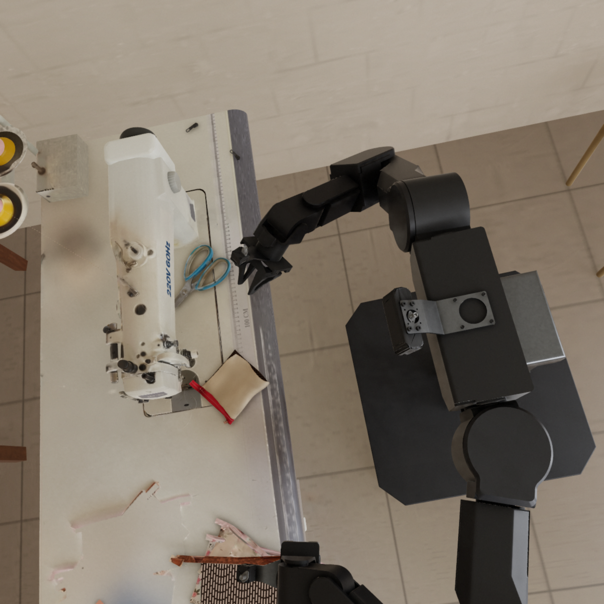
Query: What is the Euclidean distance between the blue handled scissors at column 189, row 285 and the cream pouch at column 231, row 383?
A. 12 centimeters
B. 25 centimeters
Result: B. 25 centimeters
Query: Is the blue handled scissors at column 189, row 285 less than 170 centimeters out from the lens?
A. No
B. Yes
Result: B. Yes
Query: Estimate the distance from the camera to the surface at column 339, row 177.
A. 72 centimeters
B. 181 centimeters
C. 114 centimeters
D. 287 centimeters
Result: C. 114 centimeters
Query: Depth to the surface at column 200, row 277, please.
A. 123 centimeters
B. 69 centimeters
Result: A. 123 centimeters
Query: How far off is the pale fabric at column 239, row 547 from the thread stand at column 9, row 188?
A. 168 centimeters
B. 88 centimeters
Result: B. 88 centimeters
